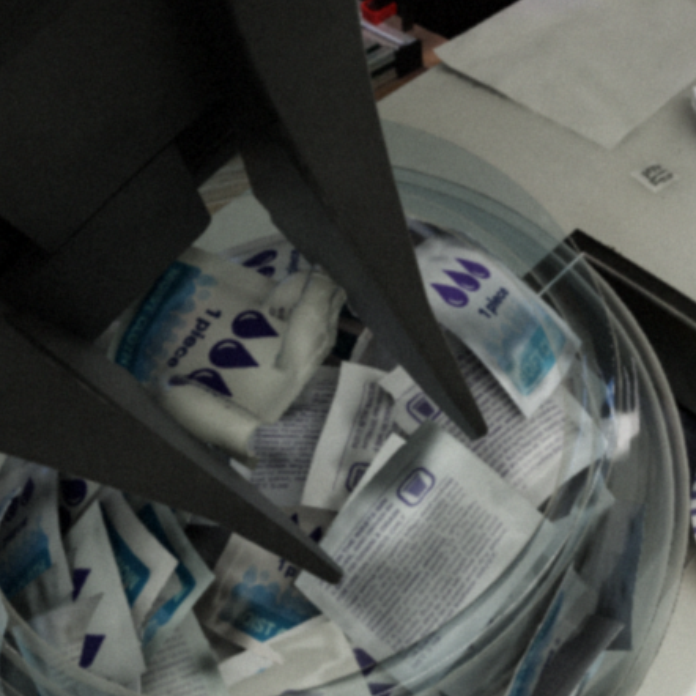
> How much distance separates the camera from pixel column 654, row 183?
Roughly 552 millimetres
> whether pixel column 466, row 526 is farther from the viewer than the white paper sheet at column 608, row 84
No
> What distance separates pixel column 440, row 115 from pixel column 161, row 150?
Roughly 508 millimetres
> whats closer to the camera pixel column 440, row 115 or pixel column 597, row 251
Pixel column 597, row 251
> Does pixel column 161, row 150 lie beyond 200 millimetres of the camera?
No
